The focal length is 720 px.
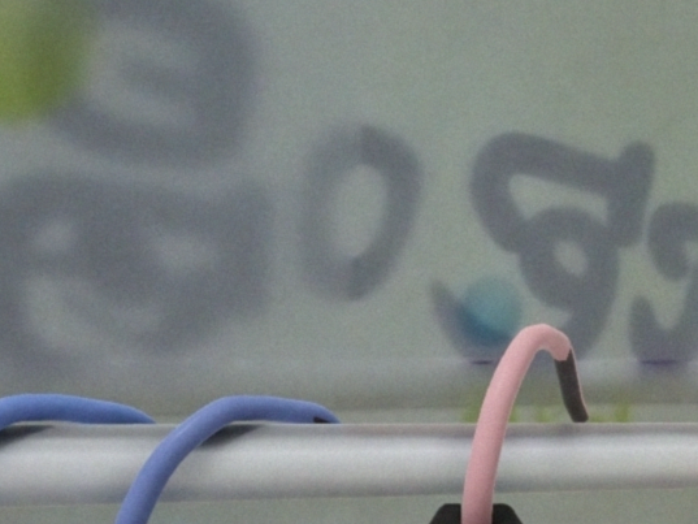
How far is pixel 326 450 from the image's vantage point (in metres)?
0.115

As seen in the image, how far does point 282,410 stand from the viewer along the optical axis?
0.122 meters

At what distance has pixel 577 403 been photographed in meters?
0.137

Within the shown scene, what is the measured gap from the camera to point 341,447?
11.5 centimetres

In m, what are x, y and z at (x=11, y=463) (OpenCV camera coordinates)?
(-0.048, 0.030, 0.112)

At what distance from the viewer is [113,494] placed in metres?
0.113

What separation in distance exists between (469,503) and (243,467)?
3.7 cm

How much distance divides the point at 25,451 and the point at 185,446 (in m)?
0.023

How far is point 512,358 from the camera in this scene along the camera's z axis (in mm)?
104

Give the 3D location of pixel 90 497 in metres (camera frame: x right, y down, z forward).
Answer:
(-0.038, 0.036, 0.113)

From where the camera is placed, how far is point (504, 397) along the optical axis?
0.099 meters

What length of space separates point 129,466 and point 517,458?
0.061 metres

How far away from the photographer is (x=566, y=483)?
0.383ft

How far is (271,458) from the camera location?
0.114 m

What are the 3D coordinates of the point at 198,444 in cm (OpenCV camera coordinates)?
(-2.2, 2.8, 11.1)
